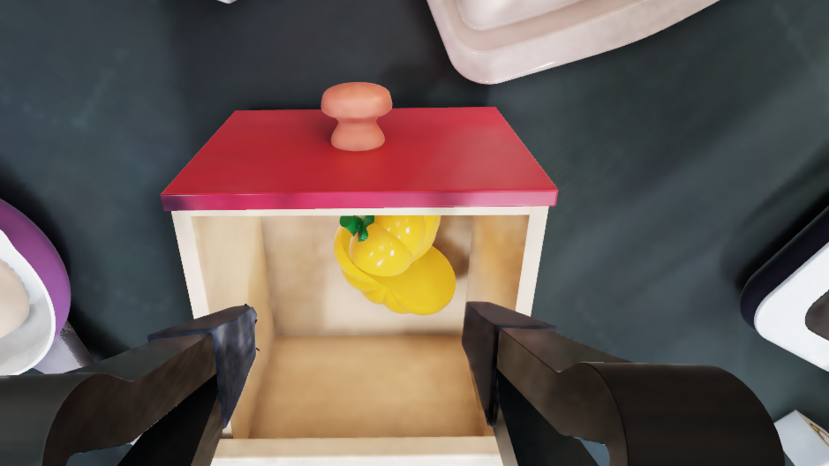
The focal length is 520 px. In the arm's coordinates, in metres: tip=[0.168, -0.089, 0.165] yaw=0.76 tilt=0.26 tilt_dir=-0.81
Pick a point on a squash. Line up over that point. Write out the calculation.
Squash: pixel (391, 273)
Going straight down, the gripper lands at: (366, 169)
Gap right in the picture ≈ 0.010 m
Gap up in the picture ≈ -0.020 m
Picture right, in the arm's axes = (cos(yaw), sin(yaw)) = (cos(0.76), sin(0.76)) = (0.725, 0.689)
Picture up, in the arm's axes = (-sin(yaw), cos(yaw)) = (-0.689, 0.725)
Move = gap right · picture right + gap up · picture up = 0.010 · (0.725, 0.689) + (-0.020) · (-0.689, 0.725) = (0.021, -0.008) m
Target = tip + move = (0.168, -0.089) + (0.021, -0.008) = (0.189, -0.097) m
Length of the move = √(0.021² + (-0.008)²) = 0.022 m
Lined up to begin with (within 0.02 m)? 0.022 ≥ 0.02, so no
